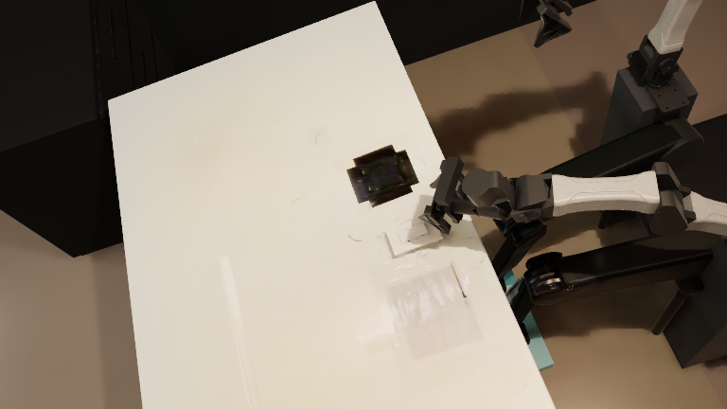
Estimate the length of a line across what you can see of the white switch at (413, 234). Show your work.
Physical size ~ 6.5 cm
Opposite edges: (409, 220), (418, 247)
Apparent size = sqrt((418 - 409)**2 + (247 - 220)**2) = 28 px
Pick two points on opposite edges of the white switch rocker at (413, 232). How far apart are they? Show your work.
Physical size ~ 5.9 cm
Opposite edges: (400, 238), (425, 228)
Apparent size = sqrt((425 - 400)**2 + (238 - 228)**2) = 27 px
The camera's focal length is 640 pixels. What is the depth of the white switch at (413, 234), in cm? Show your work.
Distance from the camera = focal length * physical size / apparent size = 640 * 6.5 / 28 = 148.6 cm
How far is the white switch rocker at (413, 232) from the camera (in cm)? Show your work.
Distance from the camera = focal length * physical size / apparent size = 640 * 5.9 / 27 = 139.9 cm
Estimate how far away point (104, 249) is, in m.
2.499
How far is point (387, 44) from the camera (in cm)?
170.4
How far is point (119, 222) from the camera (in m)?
2.348
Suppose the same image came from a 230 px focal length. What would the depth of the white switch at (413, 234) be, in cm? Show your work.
Distance from the camera = focal length * physical size / apparent size = 230 * 6.5 / 28 = 53.4 cm
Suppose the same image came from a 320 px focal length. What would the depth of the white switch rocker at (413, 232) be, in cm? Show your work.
Distance from the camera = focal length * physical size / apparent size = 320 * 5.9 / 27 = 69.9 cm
